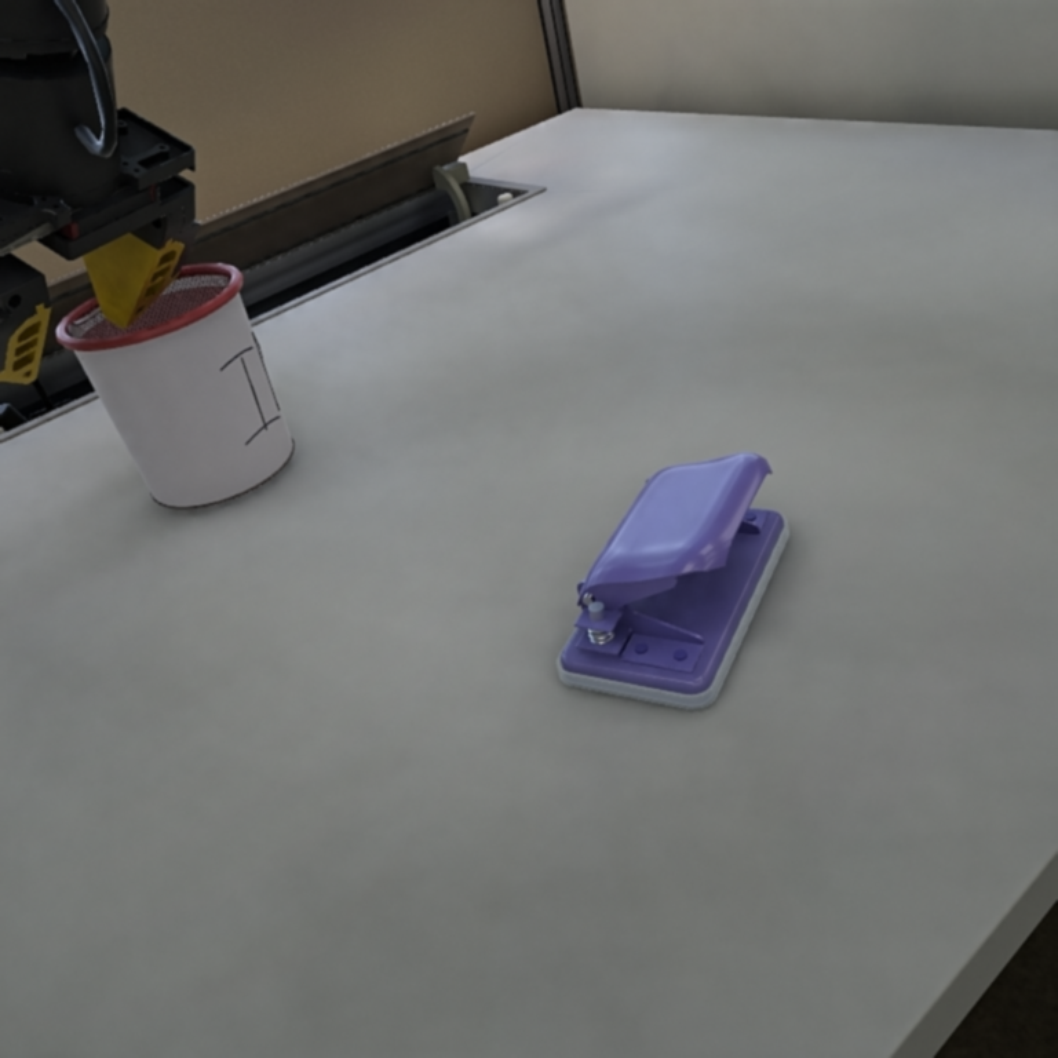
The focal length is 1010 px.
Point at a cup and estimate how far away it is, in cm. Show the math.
Position in the image: (230, 440)
Endpoints: (110, 416), (264, 363)
Size in the image = sqrt((264 - 110)**2 + (416 - 363)**2) = 163 px
Physical size ~ 7.8 cm
Depth = focal length * physical size / size in the image = 1010 * 7.8 / 163 = 48.3 cm
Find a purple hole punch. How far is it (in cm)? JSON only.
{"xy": [675, 579], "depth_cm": 32.0}
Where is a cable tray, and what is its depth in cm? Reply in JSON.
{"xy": [361, 252], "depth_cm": 89.5}
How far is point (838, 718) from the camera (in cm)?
31.5
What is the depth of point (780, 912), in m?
0.27
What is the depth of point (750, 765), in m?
0.31
